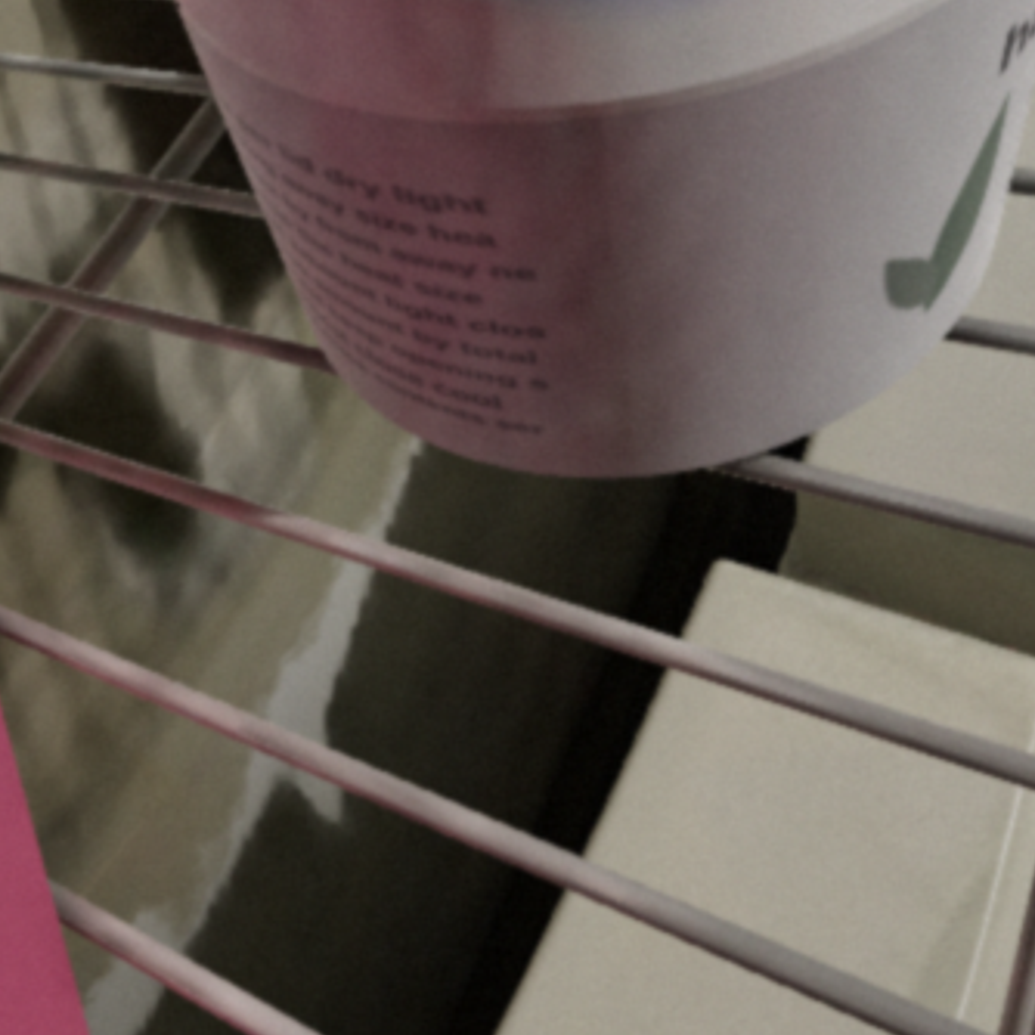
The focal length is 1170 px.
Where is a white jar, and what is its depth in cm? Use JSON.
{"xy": [556, 187], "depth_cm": 9.9}
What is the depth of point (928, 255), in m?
0.116
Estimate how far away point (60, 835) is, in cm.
51.0
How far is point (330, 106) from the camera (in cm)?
10.1
